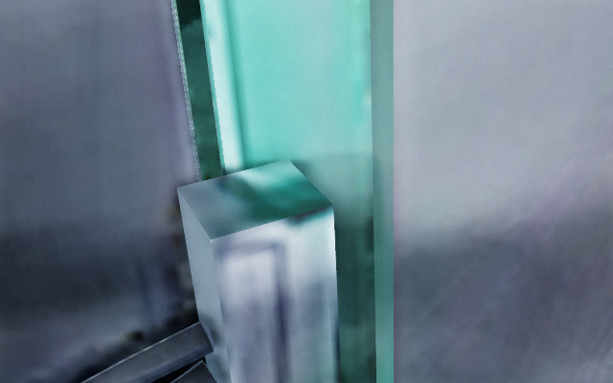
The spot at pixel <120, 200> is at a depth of 83 millimeters.
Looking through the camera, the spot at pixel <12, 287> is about 86 millimeters away.
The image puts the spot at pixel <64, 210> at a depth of 82 millimeters.
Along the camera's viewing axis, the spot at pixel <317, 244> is 79 millimeters out.
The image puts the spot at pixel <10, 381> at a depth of 93 millimeters.
